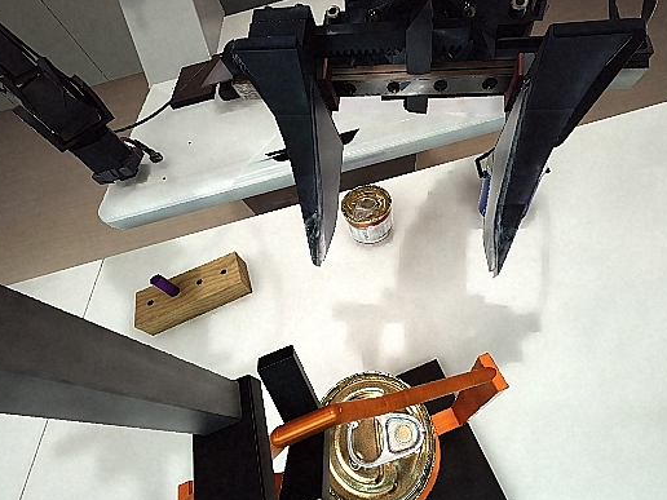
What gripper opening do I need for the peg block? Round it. Approximately 5 cm.
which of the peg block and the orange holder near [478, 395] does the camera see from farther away The peg block sits farther back.
